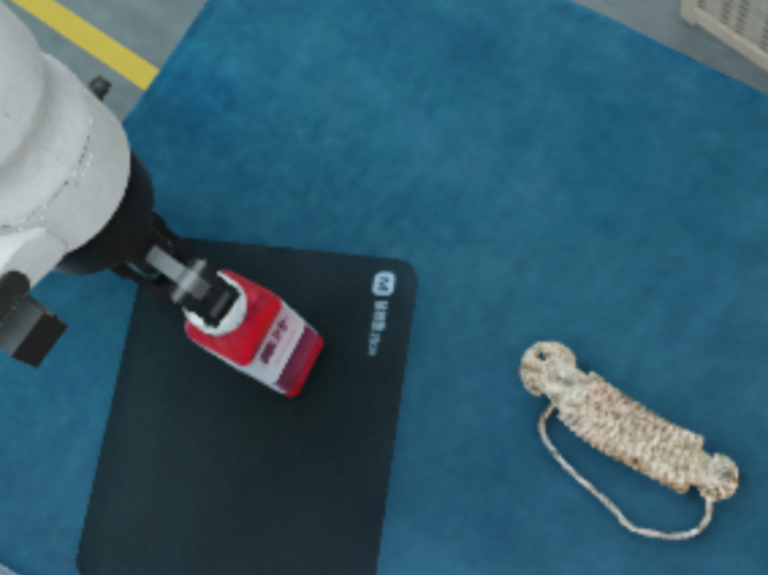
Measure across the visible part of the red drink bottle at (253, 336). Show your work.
Real size: about 5.7 cm
Edge pixels: (236, 365), (279, 296)
Size in pixels = sqrt((279 - 236)^2 + (365 - 296)^2) = 81 px
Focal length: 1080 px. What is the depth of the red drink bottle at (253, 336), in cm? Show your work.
Distance = focal length * real size / size in pixels = 1080 * 5.7 / 81 = 76.0 cm
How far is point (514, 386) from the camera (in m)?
0.839
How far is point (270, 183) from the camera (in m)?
0.960
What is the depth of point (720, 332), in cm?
81.2
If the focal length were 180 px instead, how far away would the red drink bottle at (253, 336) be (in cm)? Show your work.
Distance = focal length * real size / size in pixels = 180 * 5.7 / 81 = 12.7 cm
